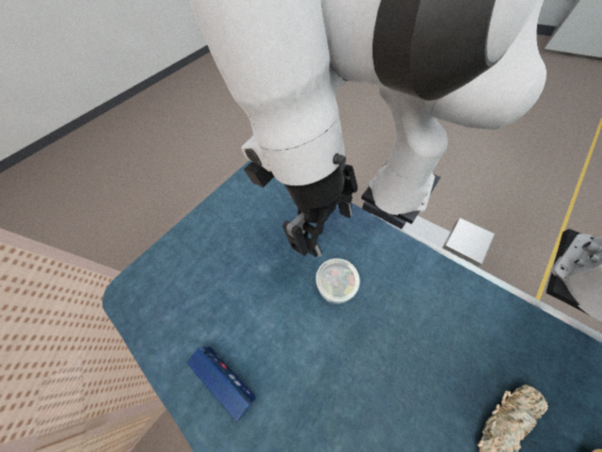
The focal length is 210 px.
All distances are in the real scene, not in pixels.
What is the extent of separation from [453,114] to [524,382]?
0.551 metres

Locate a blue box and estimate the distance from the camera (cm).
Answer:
(239, 398), 42.1 cm

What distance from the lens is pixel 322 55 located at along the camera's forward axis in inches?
6.00

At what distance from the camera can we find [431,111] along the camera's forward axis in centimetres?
38.8

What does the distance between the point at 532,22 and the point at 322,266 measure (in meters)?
0.527

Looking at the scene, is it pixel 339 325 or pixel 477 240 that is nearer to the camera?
pixel 339 325

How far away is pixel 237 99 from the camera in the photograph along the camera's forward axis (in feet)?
0.555

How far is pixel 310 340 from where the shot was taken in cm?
50.3

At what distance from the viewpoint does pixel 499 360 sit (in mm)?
449

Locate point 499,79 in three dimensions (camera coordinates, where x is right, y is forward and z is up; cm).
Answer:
(29.1, 30.9, 21.5)

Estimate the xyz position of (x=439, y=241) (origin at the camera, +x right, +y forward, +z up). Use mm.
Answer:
(773, 1168, -86)

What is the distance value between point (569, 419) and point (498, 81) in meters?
0.623

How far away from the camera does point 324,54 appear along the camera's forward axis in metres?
0.155

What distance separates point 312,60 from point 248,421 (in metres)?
0.616

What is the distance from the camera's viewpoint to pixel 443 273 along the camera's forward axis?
54.8 centimetres

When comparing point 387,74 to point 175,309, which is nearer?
point 387,74

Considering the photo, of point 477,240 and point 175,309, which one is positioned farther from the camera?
point 477,240

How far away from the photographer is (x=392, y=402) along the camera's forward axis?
43.3cm
